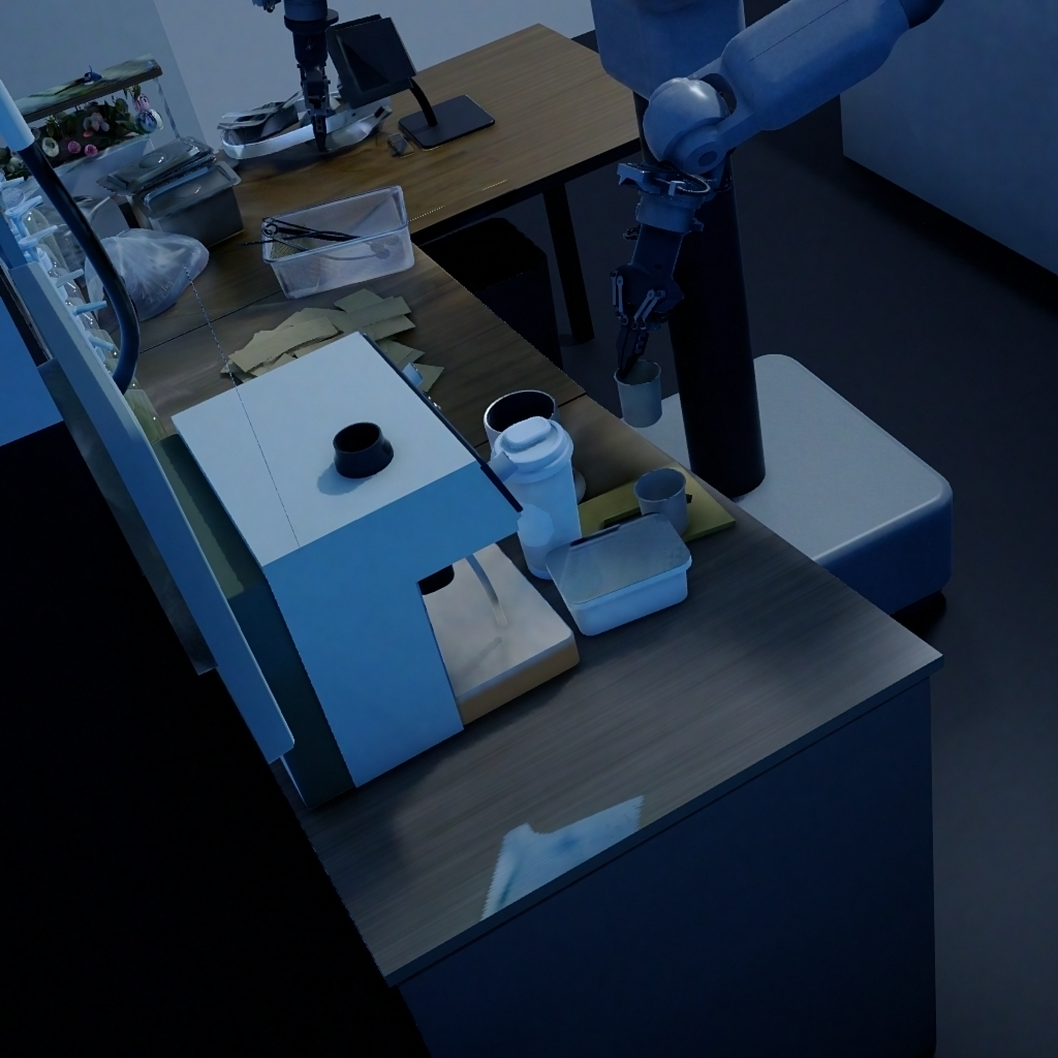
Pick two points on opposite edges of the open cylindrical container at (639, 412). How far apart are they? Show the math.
Physical span ≈ 4.9 cm
Opposite edges: (619, 394), (661, 393)
Apparent span = sqrt((661 - 619)^2 + (394 - 393)^2) = 42 px
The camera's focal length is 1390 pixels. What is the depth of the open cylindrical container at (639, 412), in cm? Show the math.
Depth = focal length * physical span / apparent span = 1390 * 4.9 / 42 = 162.2 cm
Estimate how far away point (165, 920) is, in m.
2.296
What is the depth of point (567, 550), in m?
1.552
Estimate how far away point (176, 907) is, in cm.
231.1
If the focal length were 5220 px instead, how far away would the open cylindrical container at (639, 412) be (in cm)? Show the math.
Depth = focal length * physical span / apparent span = 5220 * 4.9 / 42 = 609.0 cm
